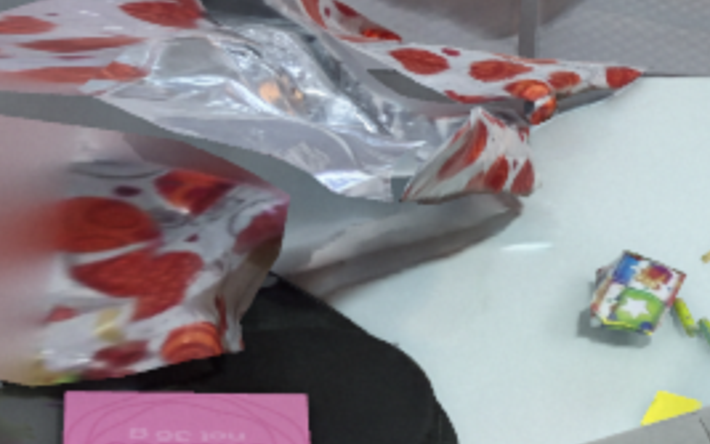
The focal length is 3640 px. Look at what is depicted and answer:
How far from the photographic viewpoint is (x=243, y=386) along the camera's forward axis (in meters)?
2.89

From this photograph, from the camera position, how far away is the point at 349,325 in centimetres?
297.1

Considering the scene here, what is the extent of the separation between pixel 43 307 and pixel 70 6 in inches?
17.44

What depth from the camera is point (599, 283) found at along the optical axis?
302.1cm

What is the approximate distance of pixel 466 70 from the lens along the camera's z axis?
3211mm

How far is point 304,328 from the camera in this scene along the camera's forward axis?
9.707 ft

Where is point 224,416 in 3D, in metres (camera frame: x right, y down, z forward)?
(-0.101, 0.151, 2.835)

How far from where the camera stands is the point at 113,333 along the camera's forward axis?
9.418 feet

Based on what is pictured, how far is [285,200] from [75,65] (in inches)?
10.52

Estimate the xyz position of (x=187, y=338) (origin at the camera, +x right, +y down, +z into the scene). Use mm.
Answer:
(-132, 92, 2866)

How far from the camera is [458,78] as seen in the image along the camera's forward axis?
3.20 metres

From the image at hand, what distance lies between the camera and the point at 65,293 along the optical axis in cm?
289.7
